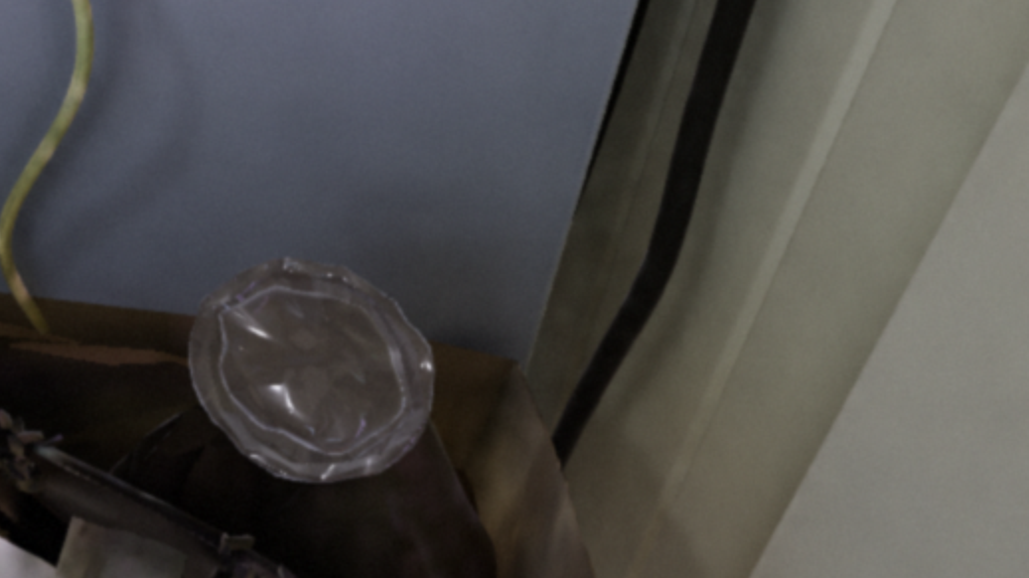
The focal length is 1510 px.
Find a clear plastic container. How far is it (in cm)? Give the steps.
Pixel: (320, 408)
Edge pixels: (237, 274), (386, 468)
Span in the image = sqrt((386 - 237)**2 + (468 - 274)**2) = 245 px
True span ~ 5.2 cm
Depth = focal length * true span / span in the image = 1510 * 5.2 / 245 = 32.0 cm
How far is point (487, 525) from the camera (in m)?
0.439
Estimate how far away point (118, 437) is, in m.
0.422
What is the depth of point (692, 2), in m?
0.424
